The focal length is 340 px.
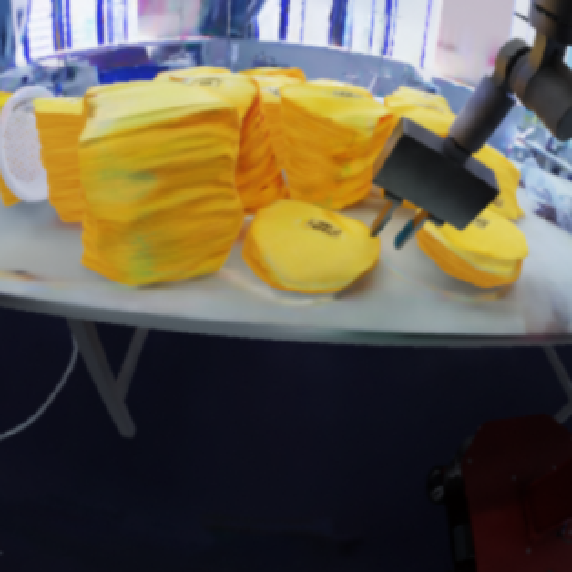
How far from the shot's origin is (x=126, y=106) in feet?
1.045

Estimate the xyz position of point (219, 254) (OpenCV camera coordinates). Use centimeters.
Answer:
(-8.6, -4.1, 43.9)

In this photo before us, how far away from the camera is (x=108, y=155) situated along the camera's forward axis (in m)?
0.305

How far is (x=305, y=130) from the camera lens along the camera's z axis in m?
0.542

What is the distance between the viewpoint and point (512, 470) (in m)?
0.688

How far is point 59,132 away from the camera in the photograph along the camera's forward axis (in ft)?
1.335

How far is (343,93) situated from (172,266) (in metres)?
0.422

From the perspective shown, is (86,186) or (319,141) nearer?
(86,186)

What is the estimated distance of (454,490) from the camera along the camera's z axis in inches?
28.98

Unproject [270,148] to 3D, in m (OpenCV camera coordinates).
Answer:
(-0.022, -0.239, 0.566)

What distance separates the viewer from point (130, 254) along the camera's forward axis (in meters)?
0.380

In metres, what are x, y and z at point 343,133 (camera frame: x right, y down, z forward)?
(0.099, -0.243, 0.516)

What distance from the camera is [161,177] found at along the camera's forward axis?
0.336 meters

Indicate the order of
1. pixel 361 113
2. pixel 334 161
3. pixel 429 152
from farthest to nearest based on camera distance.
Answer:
1. pixel 334 161
2. pixel 361 113
3. pixel 429 152

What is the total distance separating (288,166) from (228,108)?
0.287 metres

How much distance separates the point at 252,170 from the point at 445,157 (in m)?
0.303

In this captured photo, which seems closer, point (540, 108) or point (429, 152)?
point (540, 108)

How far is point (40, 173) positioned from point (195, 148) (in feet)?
1.597

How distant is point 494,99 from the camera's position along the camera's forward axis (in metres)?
0.267

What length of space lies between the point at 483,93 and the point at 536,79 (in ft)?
0.225

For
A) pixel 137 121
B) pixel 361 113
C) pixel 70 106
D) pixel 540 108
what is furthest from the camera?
pixel 361 113

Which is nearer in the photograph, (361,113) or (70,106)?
(70,106)

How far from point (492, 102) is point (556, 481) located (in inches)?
31.91
